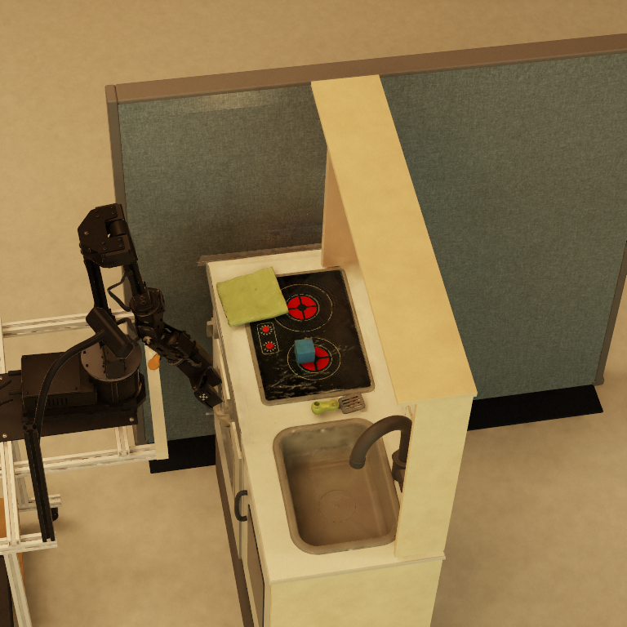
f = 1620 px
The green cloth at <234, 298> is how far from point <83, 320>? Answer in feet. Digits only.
0.9
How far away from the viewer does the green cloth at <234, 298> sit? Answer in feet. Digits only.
9.3
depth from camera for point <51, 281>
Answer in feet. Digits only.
12.3
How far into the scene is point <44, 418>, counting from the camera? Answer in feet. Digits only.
8.8
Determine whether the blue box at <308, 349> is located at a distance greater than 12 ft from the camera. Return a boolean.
false
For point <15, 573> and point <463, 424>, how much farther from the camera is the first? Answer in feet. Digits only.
1.2
